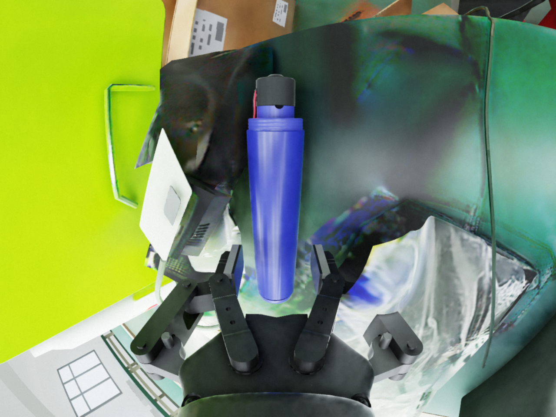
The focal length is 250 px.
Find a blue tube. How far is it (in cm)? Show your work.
Location: (277, 200)
Edge pixels: (250, 196), (300, 199)
Span in the image = √((300 − 250)² + (199 − 196)²) = 50 px
Actual span ≈ 3.6 cm
Depth = focal length × actual span ÷ span in the image = 250 × 3.6 ÷ 50 = 18.0 cm
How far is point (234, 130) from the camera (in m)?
0.170
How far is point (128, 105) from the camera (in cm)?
23.5
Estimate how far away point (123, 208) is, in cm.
26.1
